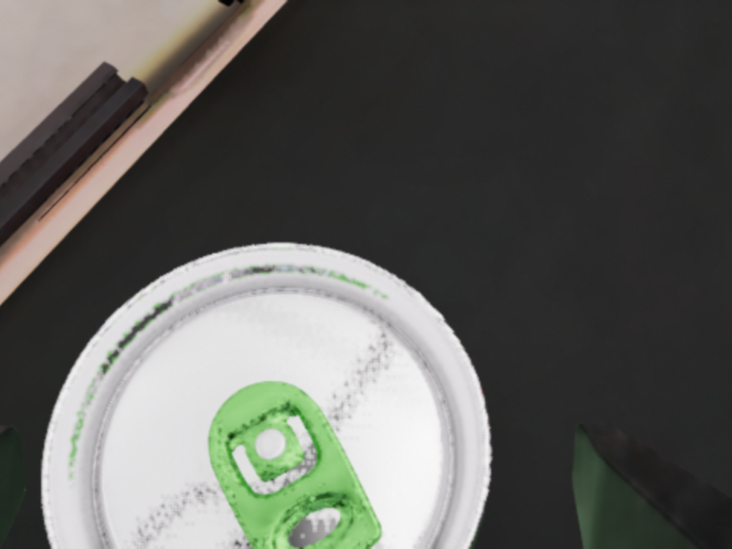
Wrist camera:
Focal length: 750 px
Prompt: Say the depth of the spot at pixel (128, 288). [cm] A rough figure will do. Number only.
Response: 25

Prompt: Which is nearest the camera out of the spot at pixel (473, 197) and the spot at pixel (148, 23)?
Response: spot at pixel (473, 197)

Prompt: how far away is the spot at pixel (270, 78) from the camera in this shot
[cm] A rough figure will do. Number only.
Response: 29

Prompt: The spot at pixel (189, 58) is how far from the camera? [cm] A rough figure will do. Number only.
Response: 30

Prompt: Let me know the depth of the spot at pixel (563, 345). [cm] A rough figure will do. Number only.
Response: 23

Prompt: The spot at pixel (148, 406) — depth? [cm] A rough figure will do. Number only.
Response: 9

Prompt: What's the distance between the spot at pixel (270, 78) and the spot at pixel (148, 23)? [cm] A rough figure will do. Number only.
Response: 127

